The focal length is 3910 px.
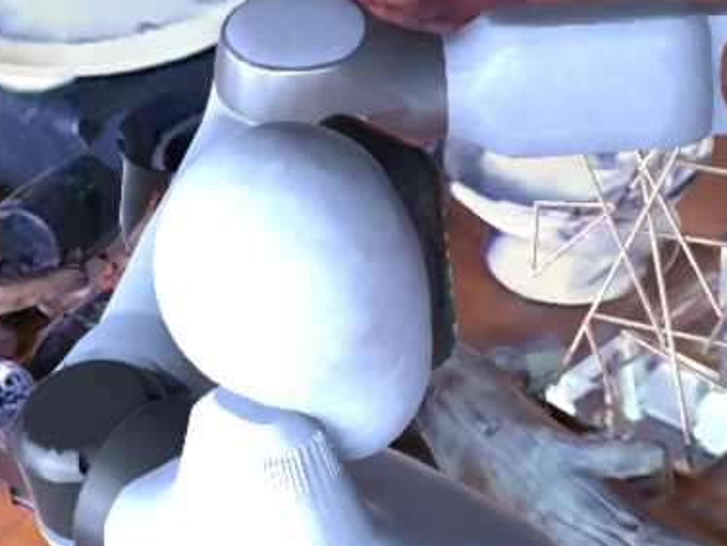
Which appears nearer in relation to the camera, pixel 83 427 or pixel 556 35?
pixel 83 427

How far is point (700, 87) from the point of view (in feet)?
8.718

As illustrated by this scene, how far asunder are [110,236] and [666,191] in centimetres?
50.4

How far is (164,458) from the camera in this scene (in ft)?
7.691

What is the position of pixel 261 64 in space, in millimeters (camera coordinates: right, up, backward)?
(-68, 139, -2606)

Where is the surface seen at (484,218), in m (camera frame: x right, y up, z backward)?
(0.101, 0.045, -3.246)

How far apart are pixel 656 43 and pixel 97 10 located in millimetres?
994

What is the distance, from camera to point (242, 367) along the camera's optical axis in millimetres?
2124

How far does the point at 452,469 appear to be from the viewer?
9.925 feet

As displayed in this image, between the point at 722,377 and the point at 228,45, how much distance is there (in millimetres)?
667

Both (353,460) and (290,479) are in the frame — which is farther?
(353,460)

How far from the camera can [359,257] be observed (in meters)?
2.107

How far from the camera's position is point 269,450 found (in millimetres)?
2167

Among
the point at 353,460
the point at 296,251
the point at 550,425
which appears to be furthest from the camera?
the point at 550,425

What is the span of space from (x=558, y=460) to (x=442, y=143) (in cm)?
44.6

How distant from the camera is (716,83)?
266.8cm

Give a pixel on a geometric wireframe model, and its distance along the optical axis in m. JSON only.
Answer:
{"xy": [610, 396], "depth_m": 3.091}

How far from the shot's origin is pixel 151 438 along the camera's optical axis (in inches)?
92.83
